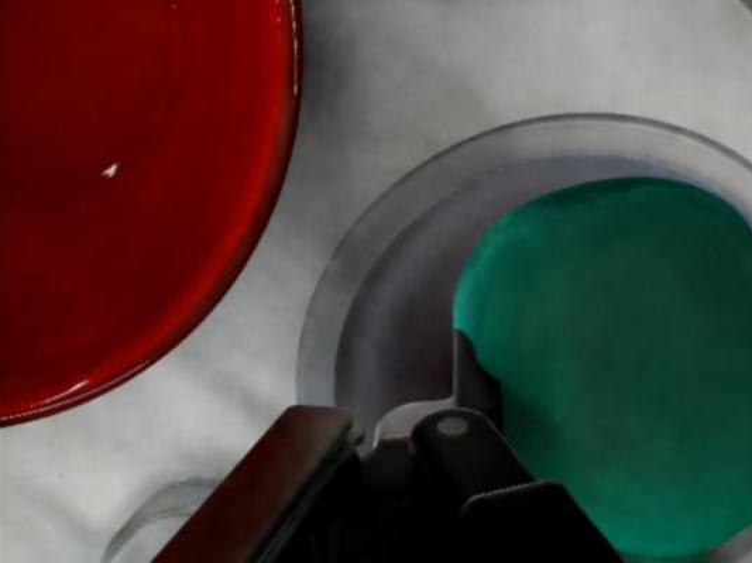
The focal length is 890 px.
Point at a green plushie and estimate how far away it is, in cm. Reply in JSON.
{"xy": [615, 330], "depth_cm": 13.0}
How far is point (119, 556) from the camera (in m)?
0.260
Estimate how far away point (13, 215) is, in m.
0.215
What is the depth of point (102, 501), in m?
0.275
